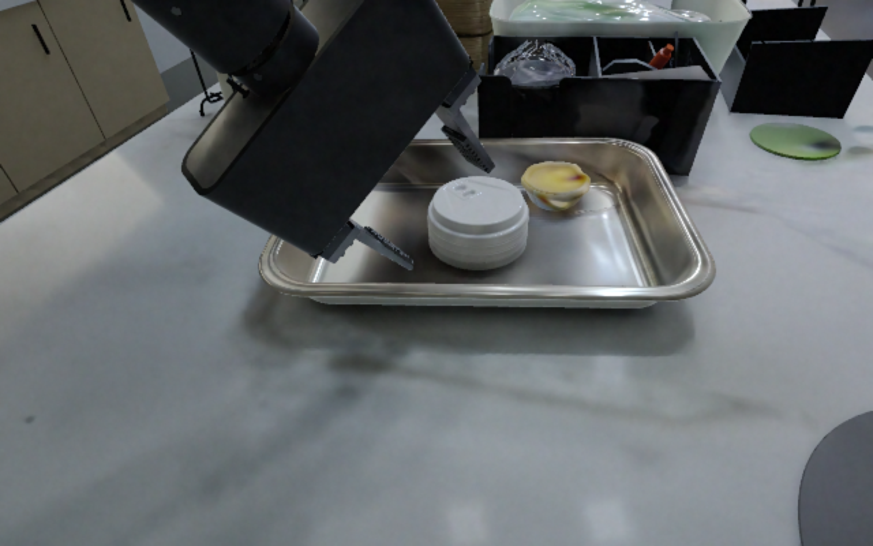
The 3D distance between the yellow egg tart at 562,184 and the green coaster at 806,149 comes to 31.5 cm.
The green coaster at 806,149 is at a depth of 59.5 cm.
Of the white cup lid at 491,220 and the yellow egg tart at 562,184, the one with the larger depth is the yellow egg tart.
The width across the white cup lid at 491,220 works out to 9.0 cm.
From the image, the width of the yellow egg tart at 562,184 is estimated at 6.6 cm.
